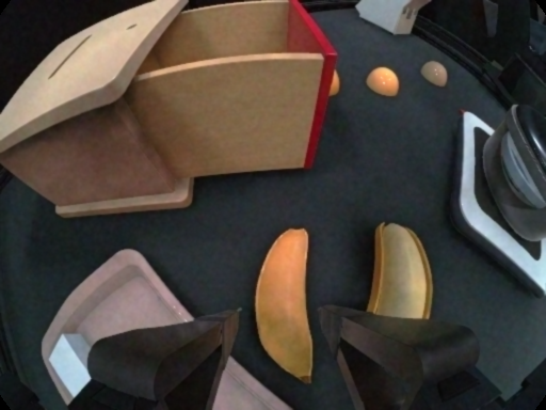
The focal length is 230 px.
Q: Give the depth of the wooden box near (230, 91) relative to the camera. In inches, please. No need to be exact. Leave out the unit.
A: 4
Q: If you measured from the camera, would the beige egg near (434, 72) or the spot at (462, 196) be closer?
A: spot at (462, 196)
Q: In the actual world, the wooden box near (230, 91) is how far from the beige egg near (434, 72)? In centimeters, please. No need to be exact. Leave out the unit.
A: 32
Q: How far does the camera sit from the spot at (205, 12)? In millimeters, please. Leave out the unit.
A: 127
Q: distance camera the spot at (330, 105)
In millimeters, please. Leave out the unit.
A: 208
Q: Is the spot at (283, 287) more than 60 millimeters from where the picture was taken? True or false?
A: true
